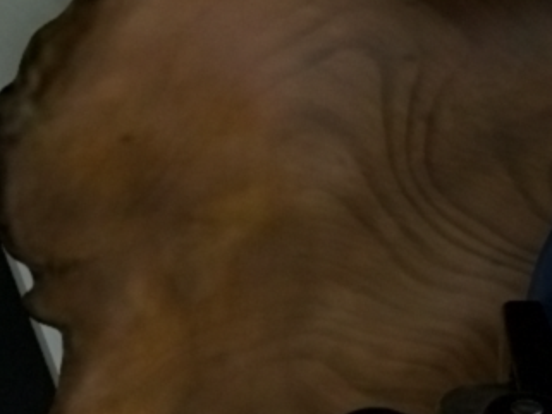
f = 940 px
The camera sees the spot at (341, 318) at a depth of 0.229 m.
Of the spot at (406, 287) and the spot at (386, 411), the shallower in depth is the spot at (386, 411).
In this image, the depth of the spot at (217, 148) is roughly 0.205 m.
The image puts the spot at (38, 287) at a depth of 0.193 m.
